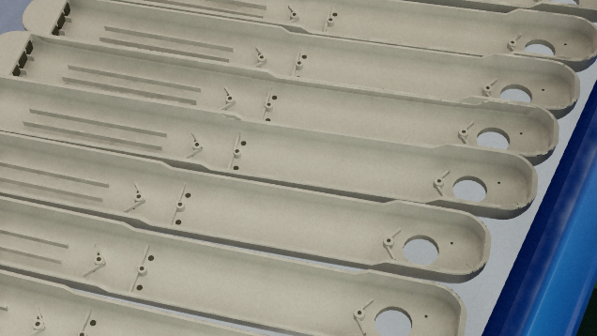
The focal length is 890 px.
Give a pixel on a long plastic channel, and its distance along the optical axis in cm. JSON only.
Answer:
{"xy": [15, 61], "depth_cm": 38.3}

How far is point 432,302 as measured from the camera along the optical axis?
322 millimetres

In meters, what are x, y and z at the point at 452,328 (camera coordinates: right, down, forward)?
(0.054, 0.056, 0.314)

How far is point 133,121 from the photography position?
37.7 centimetres

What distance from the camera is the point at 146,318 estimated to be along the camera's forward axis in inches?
12.61

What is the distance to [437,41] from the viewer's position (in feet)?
1.326

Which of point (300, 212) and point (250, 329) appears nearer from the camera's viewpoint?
point (250, 329)

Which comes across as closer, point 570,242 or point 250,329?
point 570,242

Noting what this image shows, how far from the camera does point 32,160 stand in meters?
0.364

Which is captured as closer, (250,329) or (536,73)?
(250,329)

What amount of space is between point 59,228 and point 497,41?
20.7 cm

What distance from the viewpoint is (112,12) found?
41.0 centimetres

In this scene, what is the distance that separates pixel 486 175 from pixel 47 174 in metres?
0.177

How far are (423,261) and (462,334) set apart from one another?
0.041m

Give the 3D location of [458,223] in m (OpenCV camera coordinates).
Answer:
(0.061, 0.021, 0.339)

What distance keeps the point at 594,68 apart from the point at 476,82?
56mm

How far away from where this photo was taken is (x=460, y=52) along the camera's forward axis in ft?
1.279

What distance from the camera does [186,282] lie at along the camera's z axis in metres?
0.332
